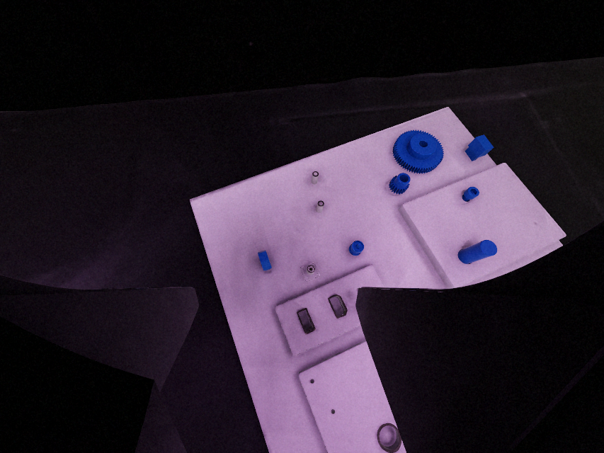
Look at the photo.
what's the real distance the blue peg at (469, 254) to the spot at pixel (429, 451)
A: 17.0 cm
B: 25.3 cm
B

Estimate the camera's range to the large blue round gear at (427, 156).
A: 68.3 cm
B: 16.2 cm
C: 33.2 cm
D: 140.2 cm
C

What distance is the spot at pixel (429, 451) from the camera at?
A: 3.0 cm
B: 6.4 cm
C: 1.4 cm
B

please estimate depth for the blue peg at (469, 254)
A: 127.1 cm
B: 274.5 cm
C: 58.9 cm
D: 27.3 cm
D

